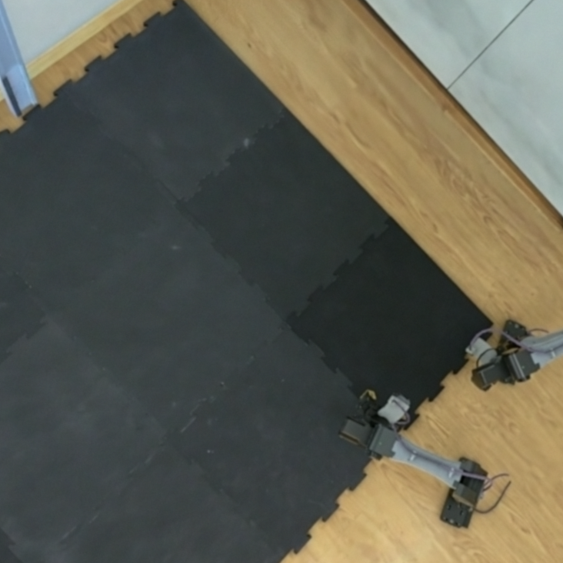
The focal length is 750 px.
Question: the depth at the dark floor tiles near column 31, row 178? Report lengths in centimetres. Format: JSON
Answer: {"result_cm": 221}

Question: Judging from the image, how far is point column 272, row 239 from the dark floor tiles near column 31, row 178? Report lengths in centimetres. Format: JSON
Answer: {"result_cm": 73}

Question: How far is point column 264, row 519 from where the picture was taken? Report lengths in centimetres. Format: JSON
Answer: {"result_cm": 218}

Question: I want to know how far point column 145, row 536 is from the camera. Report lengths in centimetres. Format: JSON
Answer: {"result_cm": 212}

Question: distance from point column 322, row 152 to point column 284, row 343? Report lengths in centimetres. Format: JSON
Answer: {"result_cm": 62}

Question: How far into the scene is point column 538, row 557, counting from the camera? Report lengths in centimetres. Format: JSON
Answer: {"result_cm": 231}

